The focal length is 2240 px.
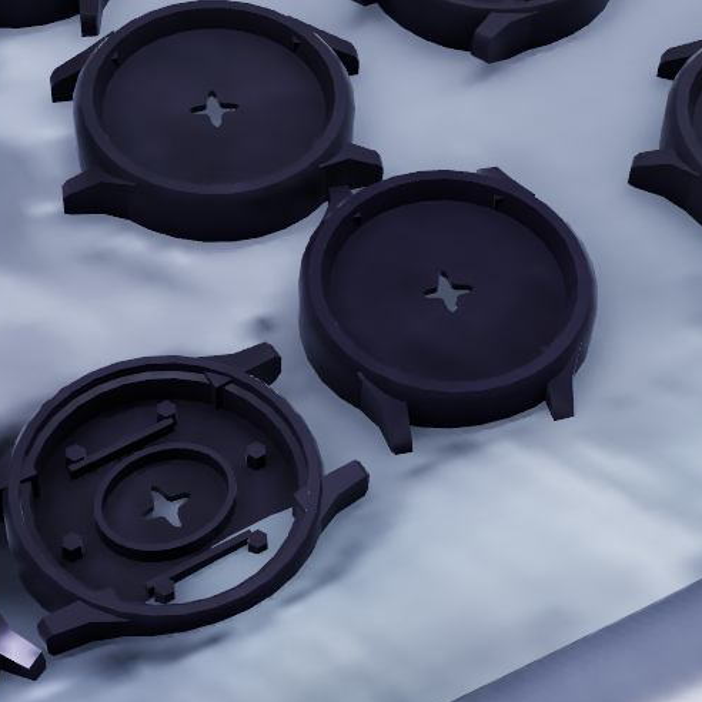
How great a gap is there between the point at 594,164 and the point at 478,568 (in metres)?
0.095

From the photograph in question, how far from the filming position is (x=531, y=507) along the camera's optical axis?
33.5 cm

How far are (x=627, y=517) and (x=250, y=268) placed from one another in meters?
0.082

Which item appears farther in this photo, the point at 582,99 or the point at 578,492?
the point at 582,99

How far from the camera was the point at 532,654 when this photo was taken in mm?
312

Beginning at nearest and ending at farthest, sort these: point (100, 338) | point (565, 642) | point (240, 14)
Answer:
point (565, 642) < point (100, 338) < point (240, 14)

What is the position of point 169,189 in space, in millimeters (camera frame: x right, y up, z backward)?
(-30, 27, -370)

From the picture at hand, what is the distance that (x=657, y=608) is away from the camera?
343 millimetres

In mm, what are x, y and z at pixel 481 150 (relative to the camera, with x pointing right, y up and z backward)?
(23, 35, -391)

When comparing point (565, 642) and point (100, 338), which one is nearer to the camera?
point (565, 642)

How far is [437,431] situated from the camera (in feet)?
1.156

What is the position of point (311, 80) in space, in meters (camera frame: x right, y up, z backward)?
(-0.007, 0.047, -0.391)

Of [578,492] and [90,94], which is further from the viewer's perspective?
[90,94]

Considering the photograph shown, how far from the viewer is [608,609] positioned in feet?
1.040

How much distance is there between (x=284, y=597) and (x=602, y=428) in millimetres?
58

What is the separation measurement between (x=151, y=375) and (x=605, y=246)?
0.083m

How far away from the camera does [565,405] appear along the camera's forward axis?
35.2cm

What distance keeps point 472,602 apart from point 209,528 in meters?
0.043

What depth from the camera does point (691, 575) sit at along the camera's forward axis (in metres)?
0.320

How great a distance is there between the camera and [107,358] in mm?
362

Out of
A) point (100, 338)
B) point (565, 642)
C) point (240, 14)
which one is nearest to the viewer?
point (565, 642)

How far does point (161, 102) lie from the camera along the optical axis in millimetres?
387

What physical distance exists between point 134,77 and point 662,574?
0.134m
